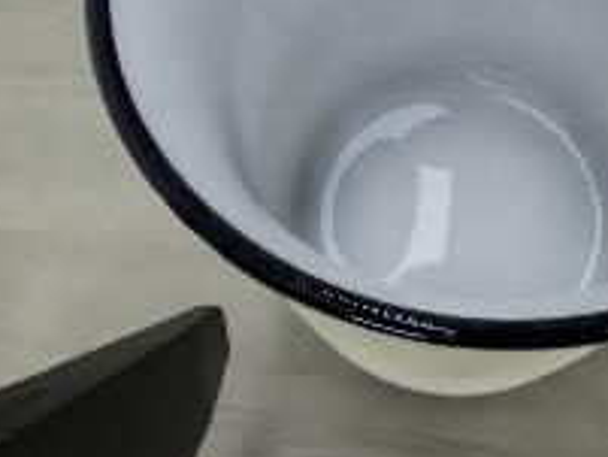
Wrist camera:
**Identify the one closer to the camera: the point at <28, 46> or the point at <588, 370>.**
the point at <588, 370>

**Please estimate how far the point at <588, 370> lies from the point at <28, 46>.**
about 0.178 m

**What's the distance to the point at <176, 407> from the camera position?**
about 0.093 m

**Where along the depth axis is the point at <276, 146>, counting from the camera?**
about 0.130 m

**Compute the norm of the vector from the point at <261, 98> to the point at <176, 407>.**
about 0.059 m

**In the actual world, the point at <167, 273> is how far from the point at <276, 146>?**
about 0.048 m

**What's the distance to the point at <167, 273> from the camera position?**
about 0.157 m

